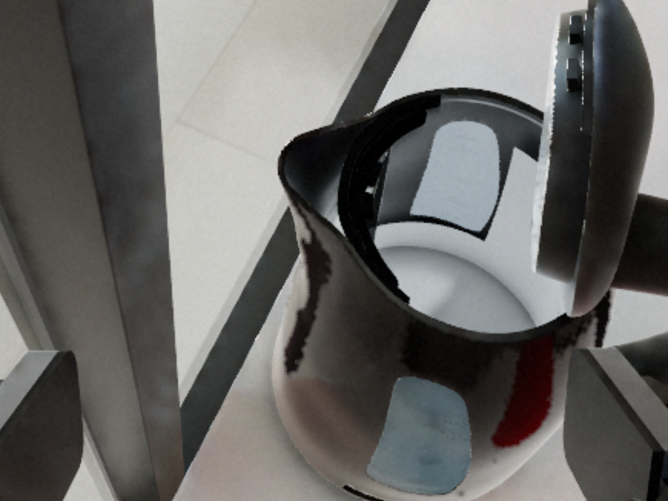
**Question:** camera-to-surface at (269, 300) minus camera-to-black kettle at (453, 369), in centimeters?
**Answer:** 86.8

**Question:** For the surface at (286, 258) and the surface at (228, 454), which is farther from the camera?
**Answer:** surface at (286, 258)

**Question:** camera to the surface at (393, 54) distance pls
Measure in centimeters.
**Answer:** 142.1

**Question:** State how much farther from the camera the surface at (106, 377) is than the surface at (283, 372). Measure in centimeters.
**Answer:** 10.6

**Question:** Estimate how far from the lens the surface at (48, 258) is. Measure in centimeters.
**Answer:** 40.2

